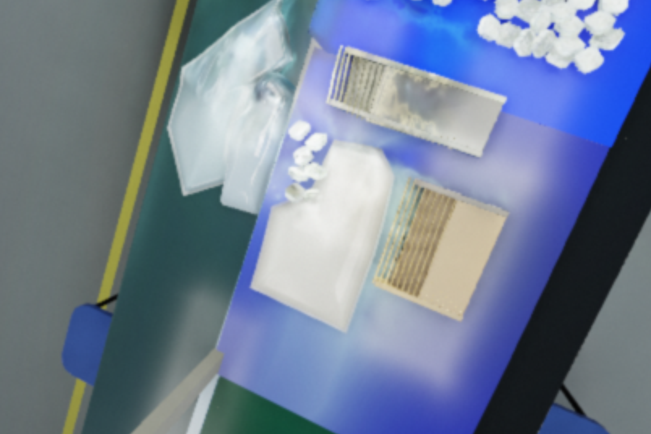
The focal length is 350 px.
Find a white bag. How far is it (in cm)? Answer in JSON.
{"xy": [348, 214], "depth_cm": 79.6}
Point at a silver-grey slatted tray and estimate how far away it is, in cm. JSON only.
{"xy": [444, 125], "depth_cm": 74.6}
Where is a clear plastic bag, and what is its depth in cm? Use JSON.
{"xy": [196, 130], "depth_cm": 91.2}
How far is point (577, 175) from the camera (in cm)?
73.7
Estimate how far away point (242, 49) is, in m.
0.87
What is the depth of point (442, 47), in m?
0.77
